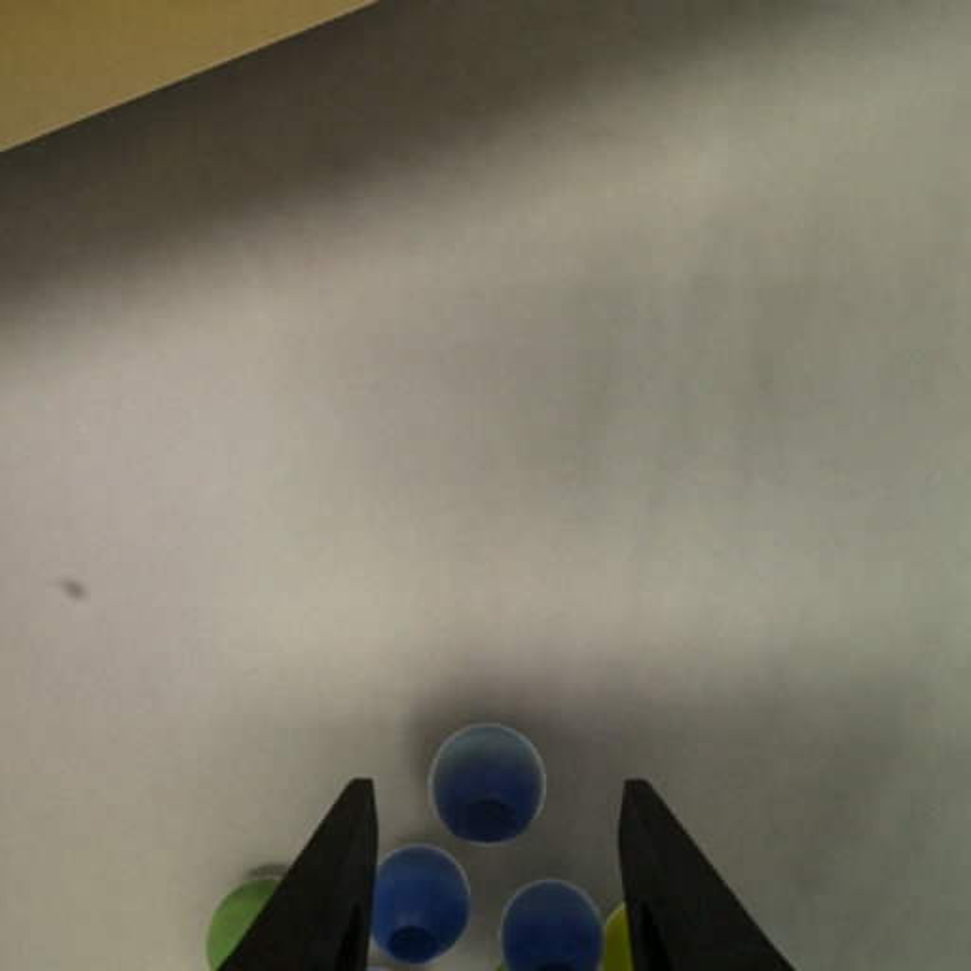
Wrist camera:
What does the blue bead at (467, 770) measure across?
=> 1.8 centimeters.
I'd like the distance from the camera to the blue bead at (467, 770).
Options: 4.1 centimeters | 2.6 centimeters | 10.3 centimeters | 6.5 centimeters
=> 10.3 centimeters
